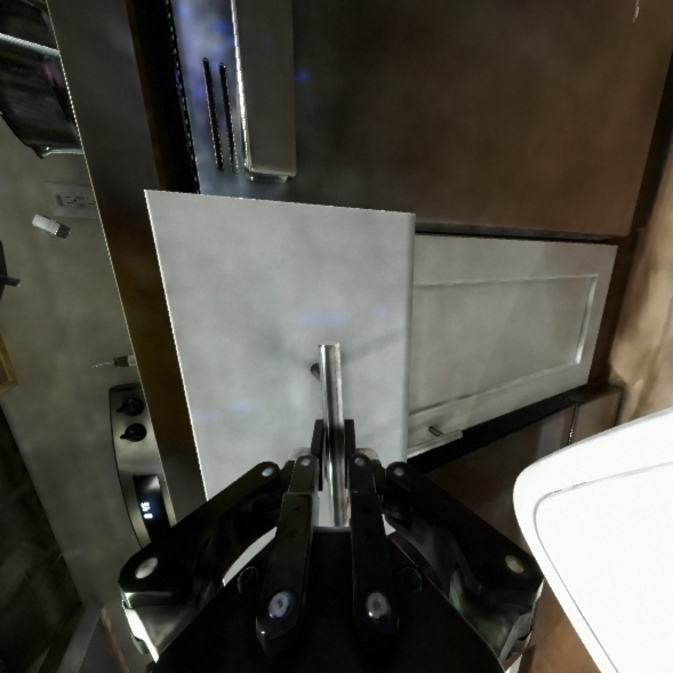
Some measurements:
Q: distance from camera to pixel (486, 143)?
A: I'd estimate 0.305 m.
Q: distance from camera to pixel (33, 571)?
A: I'd estimate 0.630 m.
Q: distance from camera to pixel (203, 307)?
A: I'd estimate 0.137 m.
